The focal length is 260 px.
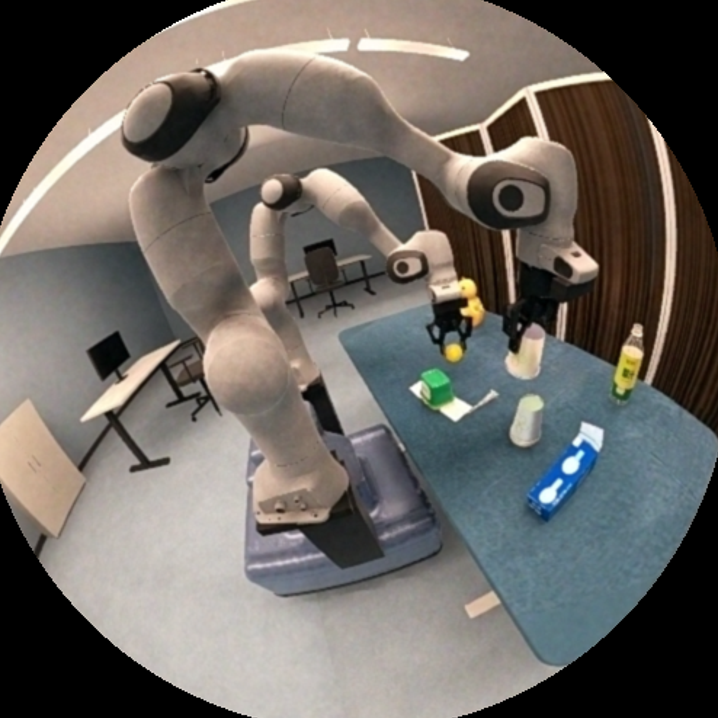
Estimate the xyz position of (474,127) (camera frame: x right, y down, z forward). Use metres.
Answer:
(0.662, -1.301, 0.945)

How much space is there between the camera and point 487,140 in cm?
94.9

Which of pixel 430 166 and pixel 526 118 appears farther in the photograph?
pixel 526 118

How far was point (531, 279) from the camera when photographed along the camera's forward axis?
307 millimetres

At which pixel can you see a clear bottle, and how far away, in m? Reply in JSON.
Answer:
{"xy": [627, 381], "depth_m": 0.388}

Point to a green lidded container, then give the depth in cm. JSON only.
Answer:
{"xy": [436, 382], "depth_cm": 63.1}

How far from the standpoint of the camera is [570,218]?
0.223 m

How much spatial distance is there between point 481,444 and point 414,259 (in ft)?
1.499

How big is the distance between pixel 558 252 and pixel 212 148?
443 millimetres

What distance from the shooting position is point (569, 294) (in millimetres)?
249

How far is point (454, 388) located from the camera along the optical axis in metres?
0.711

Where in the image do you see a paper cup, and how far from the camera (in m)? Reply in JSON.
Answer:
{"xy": [525, 414], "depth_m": 0.442}

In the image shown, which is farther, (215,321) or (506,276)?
(506,276)

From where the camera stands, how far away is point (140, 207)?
0.192 m

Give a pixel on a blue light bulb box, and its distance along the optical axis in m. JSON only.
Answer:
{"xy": [582, 457], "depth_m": 0.337}

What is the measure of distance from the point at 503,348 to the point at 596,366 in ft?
1.130

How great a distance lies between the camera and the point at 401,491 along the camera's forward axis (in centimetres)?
83.1

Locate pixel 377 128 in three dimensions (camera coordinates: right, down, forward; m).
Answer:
(0.023, -0.277, 0.225)

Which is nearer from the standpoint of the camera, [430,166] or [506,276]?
[430,166]

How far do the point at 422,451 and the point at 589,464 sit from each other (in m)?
0.366

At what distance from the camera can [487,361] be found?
0.779 m
